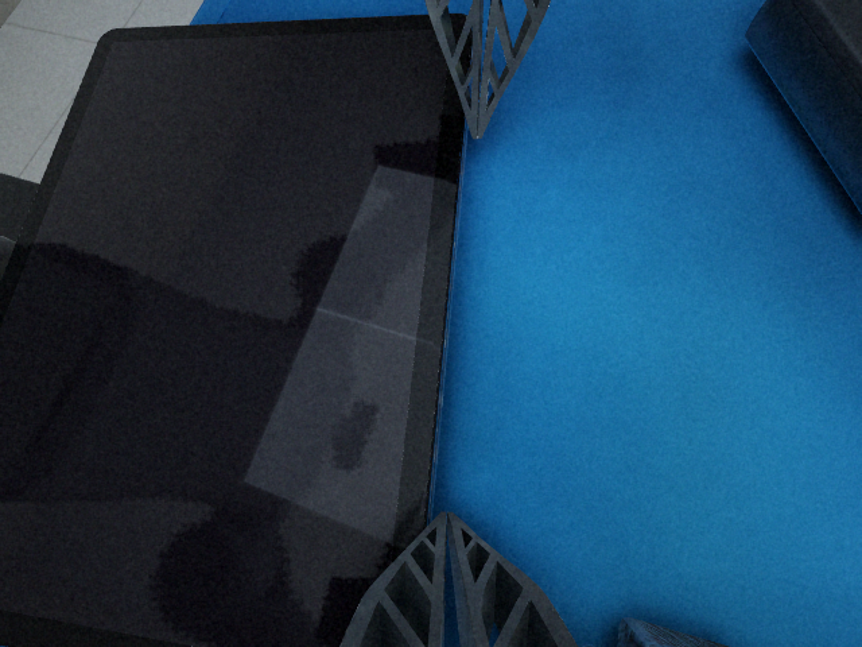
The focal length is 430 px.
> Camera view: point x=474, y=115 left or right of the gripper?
right
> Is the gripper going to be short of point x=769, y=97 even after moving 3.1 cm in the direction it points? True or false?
true
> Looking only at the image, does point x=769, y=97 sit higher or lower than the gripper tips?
higher
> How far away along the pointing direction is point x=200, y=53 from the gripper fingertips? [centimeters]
9.3 cm
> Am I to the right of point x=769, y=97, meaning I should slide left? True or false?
false
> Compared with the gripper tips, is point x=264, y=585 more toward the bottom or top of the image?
bottom
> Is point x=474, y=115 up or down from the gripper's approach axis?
up
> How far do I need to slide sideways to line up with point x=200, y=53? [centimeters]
left 10.1 cm
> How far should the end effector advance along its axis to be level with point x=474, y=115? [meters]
0.048 m
